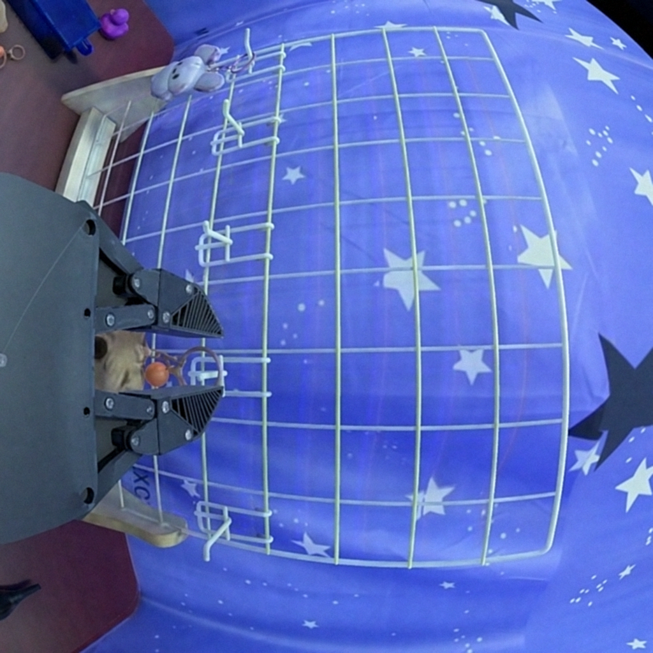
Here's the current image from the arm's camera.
[request] please estimate depth for the purple rubber duck near (110, 29)
Use centimetres. Answer in a sentence.
[reply] The estimated depth of the purple rubber duck near (110, 29) from the camera is 26.0cm.
[request] For the lavender plush keychain near (179, 83) and the white wire grid display rack near (130, 110), which is farther from the camera? Answer in a sentence.
[reply] Of the lavender plush keychain near (179, 83) and the white wire grid display rack near (130, 110), the more remote from the camera is the white wire grid display rack.
[request] Quick one: depth of the surface at (73, 439), in centimetres? Answer in a sentence.
[reply] The distance from the camera to the surface at (73, 439) is 5.9cm.
[request] Say which is nearer to the lens: the surface at (147, 59) or the surface at (125, 430). Answer in a sentence.
[reply] Of the surface at (125, 430) and the surface at (147, 59), the one nearer the lens is the surface at (125, 430).
[request] How far from the camera would you say the surface at (177, 285) is, in centimetres? Answer in a sentence.
[reply] In this image, the depth of the surface at (177, 285) is roughly 13.7cm.
[request] Out of the surface at (51, 101) and the surface at (162, 298), which one is the farther away? Answer in a sentence.
[reply] Between the surface at (51, 101) and the surface at (162, 298), the greater distance from the camera belongs to the surface at (51, 101).
[request] Tell me the distance from the camera to the surface at (25, 171). Use centimetres. Answer in a sentence.
[reply] The estimated depth of the surface at (25, 171) from the camera is 22.5cm.
